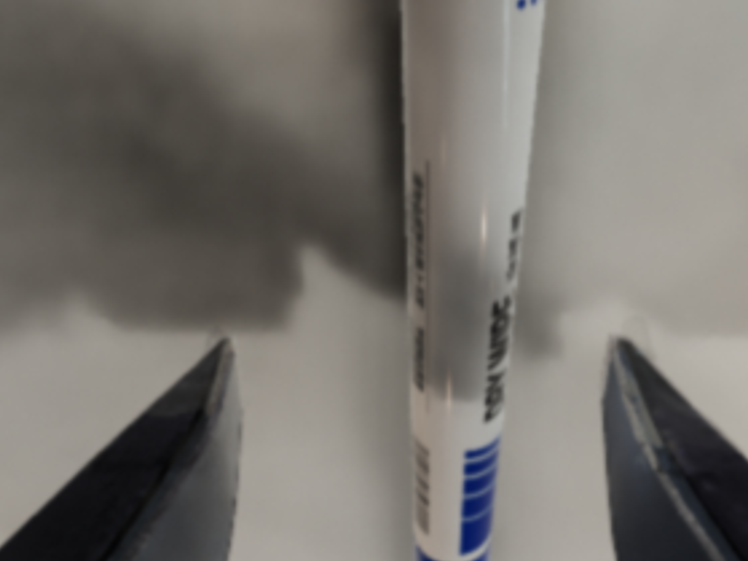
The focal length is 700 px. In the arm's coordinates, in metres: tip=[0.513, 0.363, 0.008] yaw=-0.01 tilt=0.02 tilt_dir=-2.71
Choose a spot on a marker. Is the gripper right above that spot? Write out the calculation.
Marker: at (475, 229)
Spot straight below the gripper: (424, 323)
Offset right in the picture ≈ 0.006 m
Offset up in the picture ≈ 0.017 m
Picture right, in the arm's axes = (cos(yaw), sin(yaw)) = (cos(-0.01), sin(-0.01)) = (1.000, -0.010)
Picture up, in the arm's axes = (-sin(yaw), cos(yaw)) = (0.010, 1.000)
Move = offset right × picture right + offset up × picture up = 0.006 × (1.000, -0.010) + 0.017 × (0.010, 1.000) = (0.006, 0.017) m
New position = tip + move = (0.513, 0.363) + (0.006, 0.017) = (0.519, 0.380) m
Distance to move = √(0.006² + 0.017²) = 0.018 m
Lined up (within 0.02 m)? 0.018 < 0.02, so yes
